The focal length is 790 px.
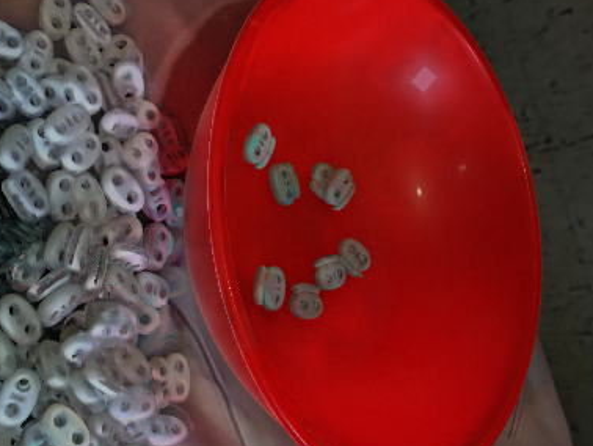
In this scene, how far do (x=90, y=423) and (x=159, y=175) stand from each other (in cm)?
11.7

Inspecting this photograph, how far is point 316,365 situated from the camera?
16.98 inches

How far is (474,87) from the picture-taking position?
1.554 feet

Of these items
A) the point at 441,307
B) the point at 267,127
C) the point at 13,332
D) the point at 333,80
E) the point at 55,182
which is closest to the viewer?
the point at 13,332

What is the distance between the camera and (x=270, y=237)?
0.42 m

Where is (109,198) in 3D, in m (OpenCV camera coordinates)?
(-0.082, -0.011, 0.339)

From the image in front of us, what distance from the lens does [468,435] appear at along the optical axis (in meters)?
0.42

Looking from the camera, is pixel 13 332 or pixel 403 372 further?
pixel 403 372

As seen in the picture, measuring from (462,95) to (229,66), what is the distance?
0.20m

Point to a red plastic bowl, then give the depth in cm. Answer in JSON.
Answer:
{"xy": [454, 231], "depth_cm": 49.6}

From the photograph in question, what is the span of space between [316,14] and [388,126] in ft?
0.32

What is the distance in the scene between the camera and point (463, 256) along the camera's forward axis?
0.49 meters

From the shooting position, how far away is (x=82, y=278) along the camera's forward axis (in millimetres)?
323

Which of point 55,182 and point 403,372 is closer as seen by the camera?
point 55,182

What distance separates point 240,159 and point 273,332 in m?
0.09

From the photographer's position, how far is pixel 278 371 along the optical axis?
406 mm

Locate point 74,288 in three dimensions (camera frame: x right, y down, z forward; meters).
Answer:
(-0.091, 0.027, 0.316)

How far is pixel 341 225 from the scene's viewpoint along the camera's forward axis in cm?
46.8
